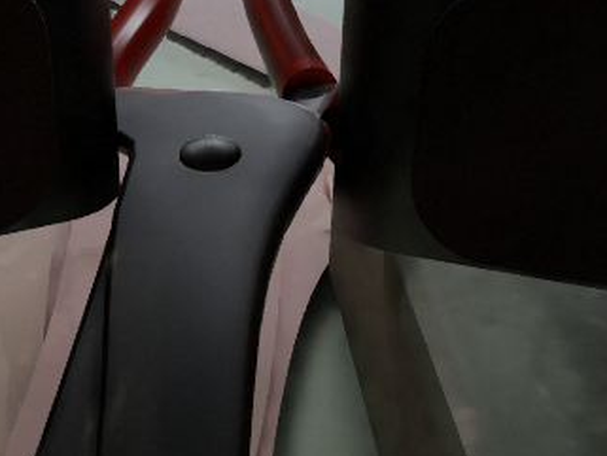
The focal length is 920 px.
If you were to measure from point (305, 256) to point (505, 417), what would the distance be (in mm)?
115

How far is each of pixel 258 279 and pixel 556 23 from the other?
0.038 meters

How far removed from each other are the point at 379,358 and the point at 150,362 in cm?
10.8

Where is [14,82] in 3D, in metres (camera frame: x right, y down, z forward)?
(-0.031, -0.016, 0.097)

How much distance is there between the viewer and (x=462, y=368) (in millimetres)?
153

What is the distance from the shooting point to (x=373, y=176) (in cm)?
10.3

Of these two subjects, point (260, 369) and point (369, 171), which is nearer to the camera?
point (369, 171)

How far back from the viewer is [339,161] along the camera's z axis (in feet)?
0.355

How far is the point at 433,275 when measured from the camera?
17.2 cm

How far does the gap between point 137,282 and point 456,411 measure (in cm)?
7.0

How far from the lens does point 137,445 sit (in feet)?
0.255

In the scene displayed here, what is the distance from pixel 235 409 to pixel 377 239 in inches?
1.26

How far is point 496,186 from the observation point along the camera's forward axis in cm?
9.6

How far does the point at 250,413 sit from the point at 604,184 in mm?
41

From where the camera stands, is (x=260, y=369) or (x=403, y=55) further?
(x=260, y=369)

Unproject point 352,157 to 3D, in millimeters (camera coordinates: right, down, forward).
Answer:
(5, -8, 105)

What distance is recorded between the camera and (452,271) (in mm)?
174

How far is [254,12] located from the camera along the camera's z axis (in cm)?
15.9

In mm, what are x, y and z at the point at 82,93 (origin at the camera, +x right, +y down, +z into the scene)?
(-25, -15, 105)

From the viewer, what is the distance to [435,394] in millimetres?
152
